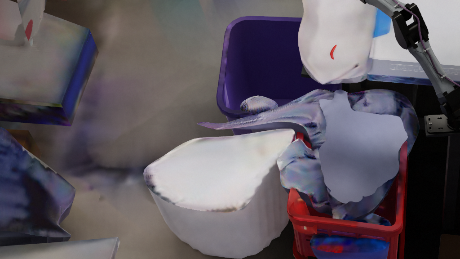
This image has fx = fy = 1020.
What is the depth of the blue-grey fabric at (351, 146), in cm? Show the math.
Real size ~ 27.8 cm
Opposite edges: (320, 146), (400, 147)
Size in pixels = sqrt((400 - 320)**2 + (147 - 146)**2) = 80 px
Distance = focal length * real size / size in pixels = 1020 * 27.8 / 80 = 354.4 cm
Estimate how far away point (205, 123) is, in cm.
396.8
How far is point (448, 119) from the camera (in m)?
3.45
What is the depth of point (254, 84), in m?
4.47
